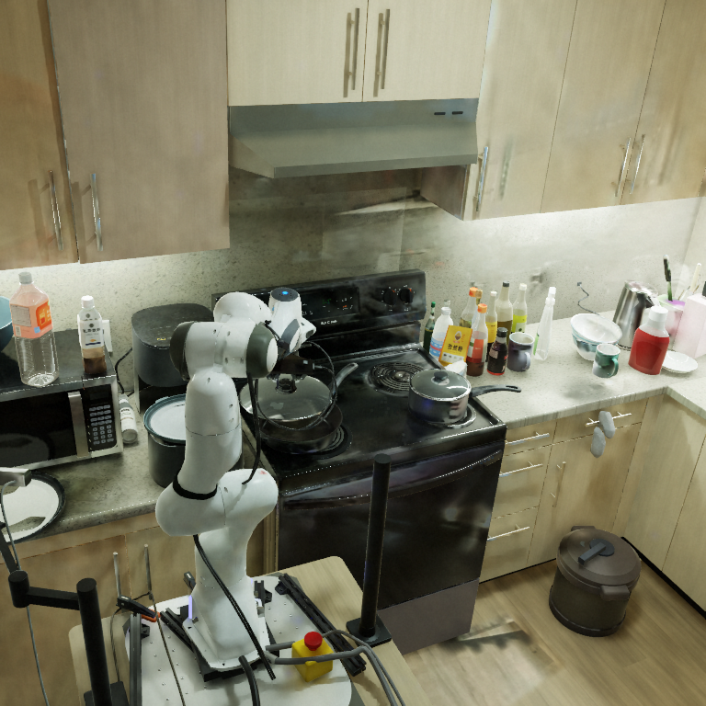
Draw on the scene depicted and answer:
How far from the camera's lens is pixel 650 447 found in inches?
118.65

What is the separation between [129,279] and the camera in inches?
95.70

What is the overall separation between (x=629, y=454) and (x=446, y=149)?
146.6 cm

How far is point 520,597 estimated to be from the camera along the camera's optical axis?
305.3 cm

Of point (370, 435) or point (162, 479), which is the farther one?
point (370, 435)

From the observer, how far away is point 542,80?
238.1 centimetres

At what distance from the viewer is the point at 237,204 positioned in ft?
8.081

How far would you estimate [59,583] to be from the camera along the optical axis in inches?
84.17

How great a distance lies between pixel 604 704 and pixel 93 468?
1852mm

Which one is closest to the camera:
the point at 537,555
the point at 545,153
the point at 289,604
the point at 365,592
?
the point at 365,592

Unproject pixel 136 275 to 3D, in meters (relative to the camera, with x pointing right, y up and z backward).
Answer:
(-0.674, 0.242, -2.434)

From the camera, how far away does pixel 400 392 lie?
2656 millimetres

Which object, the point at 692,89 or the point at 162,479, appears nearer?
the point at 162,479

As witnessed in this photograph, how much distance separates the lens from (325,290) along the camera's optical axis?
261.4 cm

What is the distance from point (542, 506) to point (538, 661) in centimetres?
54.5

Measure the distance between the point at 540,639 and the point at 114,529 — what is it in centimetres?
163.2

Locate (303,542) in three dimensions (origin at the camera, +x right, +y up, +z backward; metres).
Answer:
(-0.144, -0.554, -2.284)
